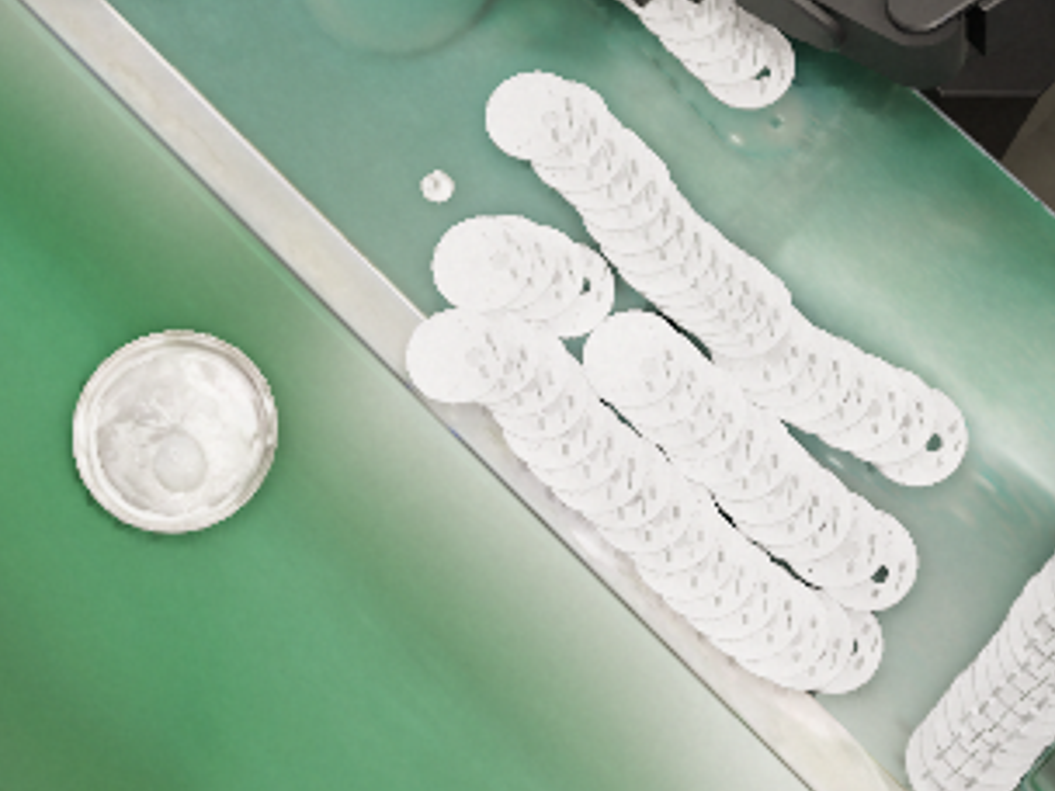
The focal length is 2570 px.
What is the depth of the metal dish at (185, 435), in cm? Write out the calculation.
Physical span ≈ 13.2 cm
Edge pixels: (129, 523), (221, 340)
Span in the image = √((221 - 129)² + (523 - 340)²) = 205 px
Distance from the camera = focal length · physical span / span in the image = 2570 · 13.2 / 205 = 165.5 cm
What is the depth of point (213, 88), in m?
1.763
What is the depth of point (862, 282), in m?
1.706
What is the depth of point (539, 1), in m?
1.782
